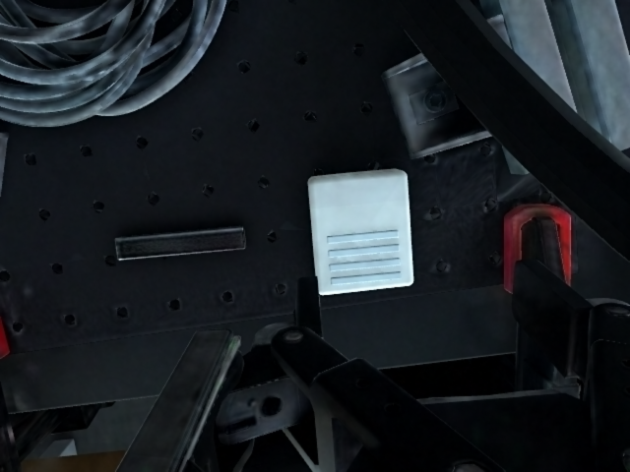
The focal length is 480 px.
axial distance tip to point column 500, row 375: 77 mm
hand lateral shift for the flat bar @ column 212, row 243: 81 mm left
end effector centering move for the grey cable coil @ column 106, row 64: 114 mm left, then 74 mm up
finger-to-point column 122, row 376 gap: 163 mm
point column 500, row 375 left/right from fingers: 73 mm right
sideways move to point column 524, row 379: 64 mm right
forward gap from fingertips along the approach axis to the grey cable coil: 42 mm
